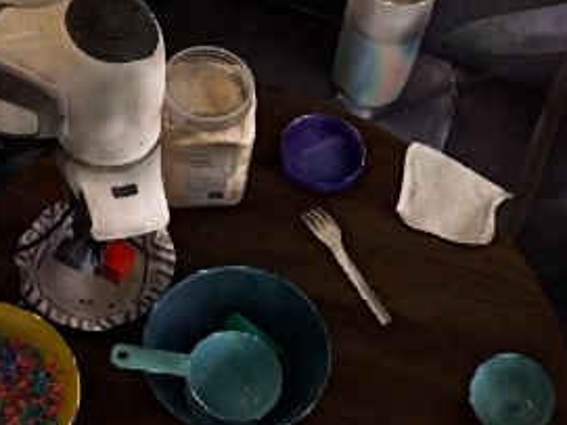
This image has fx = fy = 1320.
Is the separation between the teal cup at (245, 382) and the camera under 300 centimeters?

Yes.

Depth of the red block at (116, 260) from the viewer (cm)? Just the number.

126

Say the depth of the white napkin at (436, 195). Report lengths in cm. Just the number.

141

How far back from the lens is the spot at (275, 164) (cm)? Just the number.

142

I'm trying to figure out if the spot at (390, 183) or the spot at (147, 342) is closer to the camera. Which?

spot at (147, 342)

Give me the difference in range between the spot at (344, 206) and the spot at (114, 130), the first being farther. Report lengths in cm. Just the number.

38

